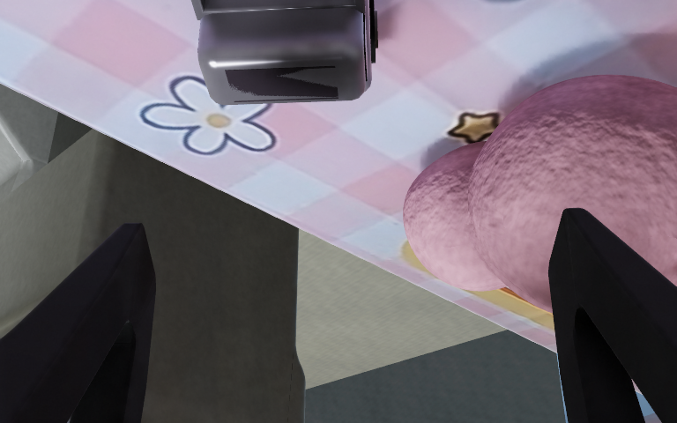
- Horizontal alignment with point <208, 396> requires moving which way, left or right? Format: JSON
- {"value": "left"}
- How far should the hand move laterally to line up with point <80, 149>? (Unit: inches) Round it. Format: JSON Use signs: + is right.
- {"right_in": -6}
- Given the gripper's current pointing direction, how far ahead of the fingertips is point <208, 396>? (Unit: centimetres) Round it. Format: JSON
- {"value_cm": 18}
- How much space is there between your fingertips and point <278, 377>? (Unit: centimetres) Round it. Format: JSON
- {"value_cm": 41}
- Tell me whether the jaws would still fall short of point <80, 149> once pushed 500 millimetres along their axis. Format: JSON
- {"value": false}
